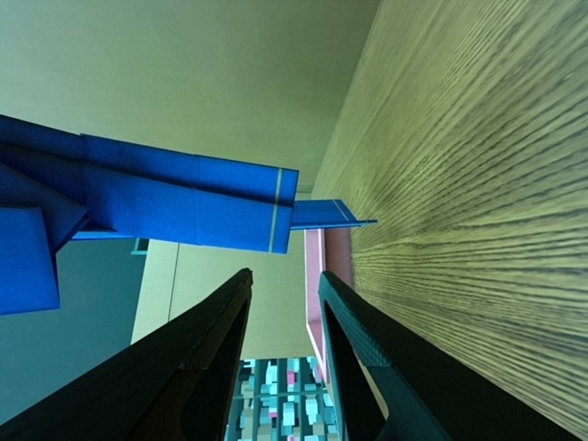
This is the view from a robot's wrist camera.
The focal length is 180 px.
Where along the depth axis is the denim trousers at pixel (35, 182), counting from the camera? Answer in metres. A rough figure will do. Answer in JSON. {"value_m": 0.12}
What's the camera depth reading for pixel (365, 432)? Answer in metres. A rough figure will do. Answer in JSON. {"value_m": 0.06}
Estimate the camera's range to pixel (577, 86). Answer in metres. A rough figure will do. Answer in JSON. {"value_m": 0.10}
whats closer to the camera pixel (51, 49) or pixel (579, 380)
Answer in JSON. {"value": "pixel (579, 380)"}
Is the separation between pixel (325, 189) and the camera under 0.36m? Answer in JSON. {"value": false}
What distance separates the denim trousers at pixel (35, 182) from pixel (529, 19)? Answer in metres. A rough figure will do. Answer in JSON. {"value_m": 0.33}
